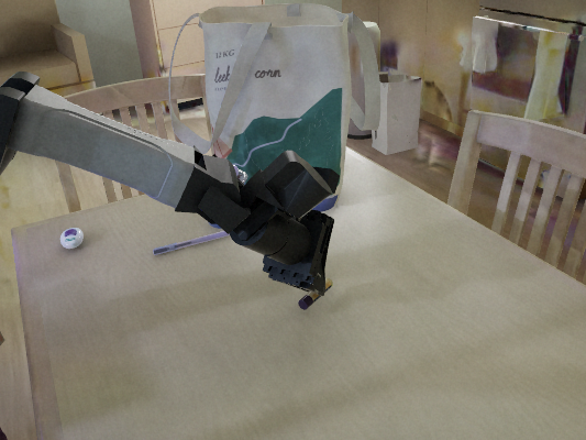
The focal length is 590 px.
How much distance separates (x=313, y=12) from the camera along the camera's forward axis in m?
1.12

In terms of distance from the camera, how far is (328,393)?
70.0 cm

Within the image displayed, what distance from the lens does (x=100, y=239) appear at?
1061mm

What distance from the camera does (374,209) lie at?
1100mm

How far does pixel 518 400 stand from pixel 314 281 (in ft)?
0.89

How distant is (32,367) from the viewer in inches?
30.21

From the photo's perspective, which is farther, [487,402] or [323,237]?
[323,237]

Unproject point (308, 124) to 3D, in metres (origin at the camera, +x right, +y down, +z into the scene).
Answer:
(0.028, -0.173, 1.066)

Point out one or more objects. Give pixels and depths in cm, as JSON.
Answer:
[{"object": "white bag", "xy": [254, 92], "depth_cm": 103.7}, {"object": "chair", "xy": [522, 136], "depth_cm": 116.4}]

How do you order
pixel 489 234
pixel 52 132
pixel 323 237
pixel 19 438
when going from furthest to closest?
1. pixel 19 438
2. pixel 489 234
3. pixel 323 237
4. pixel 52 132

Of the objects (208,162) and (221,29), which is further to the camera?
(221,29)

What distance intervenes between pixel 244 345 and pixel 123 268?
0.980 feet

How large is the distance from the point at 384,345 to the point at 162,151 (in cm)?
38.1

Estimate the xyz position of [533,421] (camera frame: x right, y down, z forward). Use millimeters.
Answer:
(262, 220, 648)

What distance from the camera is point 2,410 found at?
5.690 feet

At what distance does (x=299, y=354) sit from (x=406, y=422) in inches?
6.53

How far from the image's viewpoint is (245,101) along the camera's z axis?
105.5cm

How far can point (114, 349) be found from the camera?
79.0cm
